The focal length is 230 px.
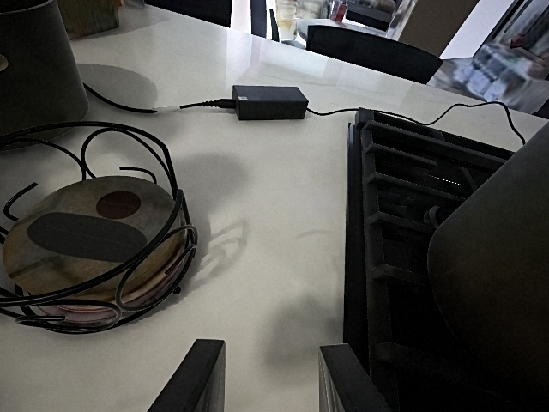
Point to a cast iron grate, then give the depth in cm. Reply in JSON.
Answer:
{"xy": [399, 358], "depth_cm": 14.1}

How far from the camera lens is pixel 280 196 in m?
0.255

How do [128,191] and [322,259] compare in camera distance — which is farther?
[322,259]

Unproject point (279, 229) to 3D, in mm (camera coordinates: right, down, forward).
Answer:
(5, 23, 226)

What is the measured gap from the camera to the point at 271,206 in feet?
0.798

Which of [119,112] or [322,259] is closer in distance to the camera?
[322,259]

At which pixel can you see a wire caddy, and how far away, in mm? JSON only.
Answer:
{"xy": [155, 242], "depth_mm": 109}

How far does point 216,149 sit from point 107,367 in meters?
0.227

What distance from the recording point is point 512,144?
46.0 cm

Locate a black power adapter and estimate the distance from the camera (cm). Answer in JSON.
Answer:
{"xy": [278, 100], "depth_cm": 33.3}

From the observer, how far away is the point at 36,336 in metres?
0.142

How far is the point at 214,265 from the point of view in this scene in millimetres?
191

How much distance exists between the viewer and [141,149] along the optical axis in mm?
263

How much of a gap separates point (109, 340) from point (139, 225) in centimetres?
7.5

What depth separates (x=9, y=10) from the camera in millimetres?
252

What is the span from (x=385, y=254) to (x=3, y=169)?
0.391 meters

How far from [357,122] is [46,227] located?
382 mm

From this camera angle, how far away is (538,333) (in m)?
0.106

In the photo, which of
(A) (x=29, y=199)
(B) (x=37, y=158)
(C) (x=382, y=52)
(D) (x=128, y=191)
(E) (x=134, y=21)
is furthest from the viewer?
(C) (x=382, y=52)

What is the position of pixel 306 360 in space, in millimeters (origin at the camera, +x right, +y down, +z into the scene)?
(23, 108, 160)
